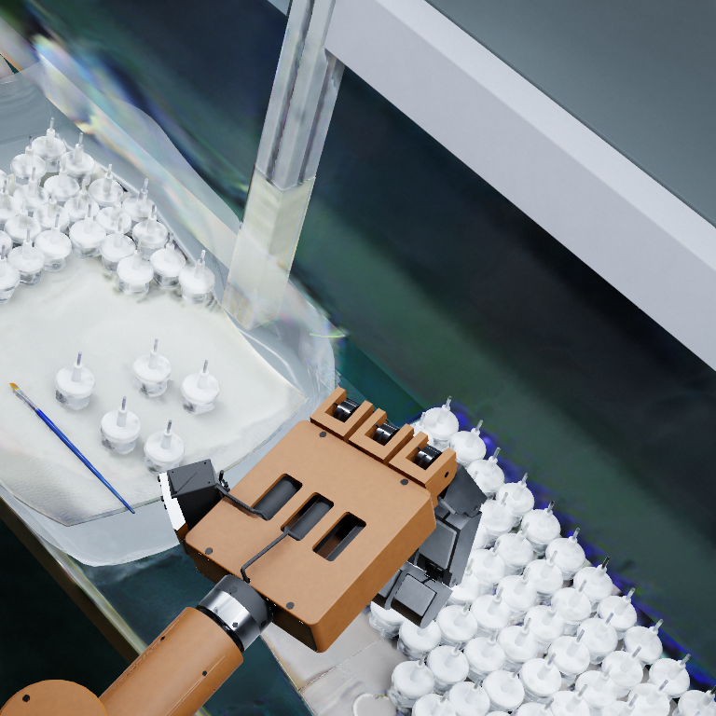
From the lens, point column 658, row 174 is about 112 cm away.
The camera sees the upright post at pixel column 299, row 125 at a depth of 131 cm.
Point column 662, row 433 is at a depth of 154 cm.
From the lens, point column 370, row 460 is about 101 cm away.
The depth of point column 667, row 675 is 130 cm.
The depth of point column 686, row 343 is 110 cm.
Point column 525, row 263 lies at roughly 167 cm from the camera.
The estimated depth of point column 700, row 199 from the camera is 111 cm.
